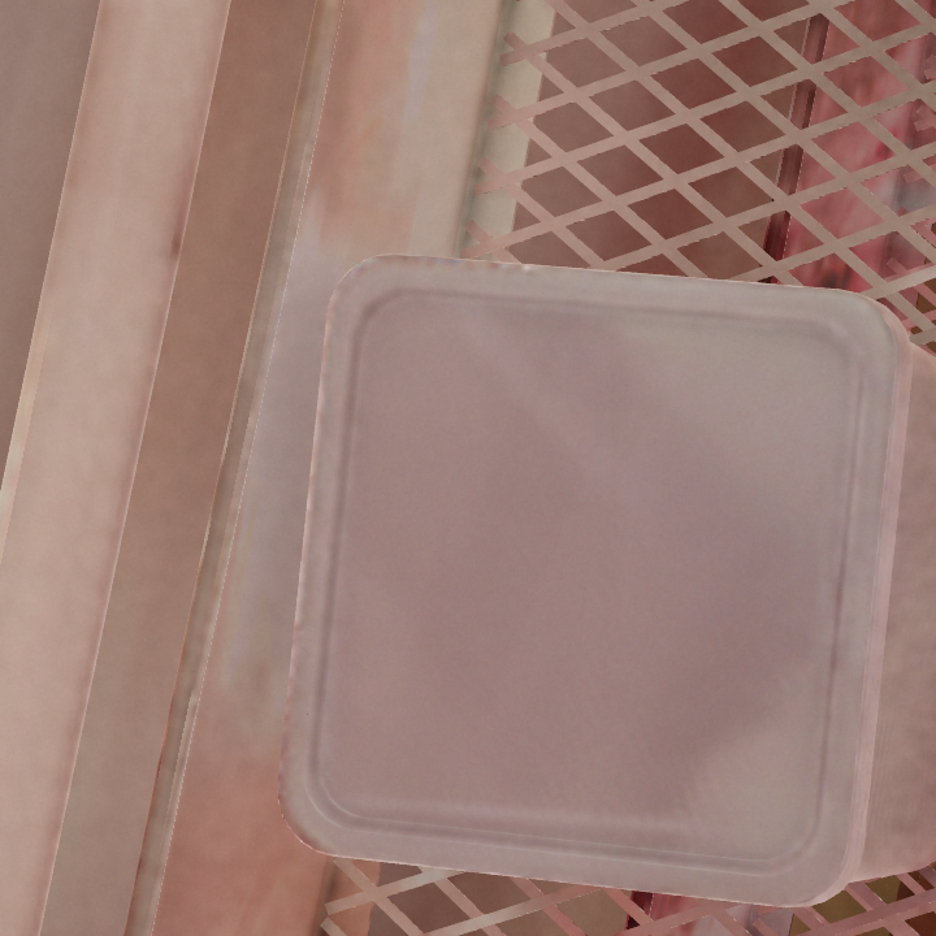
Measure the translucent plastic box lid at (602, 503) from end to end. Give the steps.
True span ≈ 10.0 cm
Opposite edges: (563, 882), (627, 271)
Span in pixels = √((627 − 563)² + (882 − 271)²) = 614 px
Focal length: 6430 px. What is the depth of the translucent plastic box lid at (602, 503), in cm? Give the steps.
Distance from the camera = focal length × true span / span in pixels = 6430 × 10.0 / 614 = 104.7 cm
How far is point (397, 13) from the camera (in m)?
1.107
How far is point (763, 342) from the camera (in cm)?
103.8
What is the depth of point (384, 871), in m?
1.375
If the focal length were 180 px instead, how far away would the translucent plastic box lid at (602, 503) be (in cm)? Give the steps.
Distance from the camera = focal length × true span / span in pixels = 180 × 10.0 / 614 = 2.9 cm
